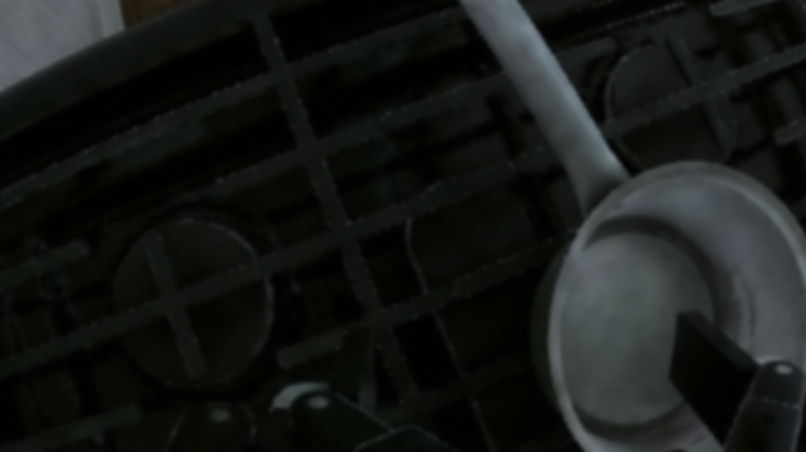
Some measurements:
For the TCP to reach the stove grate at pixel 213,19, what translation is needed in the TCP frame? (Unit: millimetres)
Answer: 158 mm left, 117 mm up and 192 mm forward
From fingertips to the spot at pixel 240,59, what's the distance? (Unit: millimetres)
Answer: 281 mm
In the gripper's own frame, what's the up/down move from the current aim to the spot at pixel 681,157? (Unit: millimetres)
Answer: 29 mm up
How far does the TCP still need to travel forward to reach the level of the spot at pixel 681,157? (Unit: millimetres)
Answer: 218 mm
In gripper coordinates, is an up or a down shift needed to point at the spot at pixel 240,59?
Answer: up
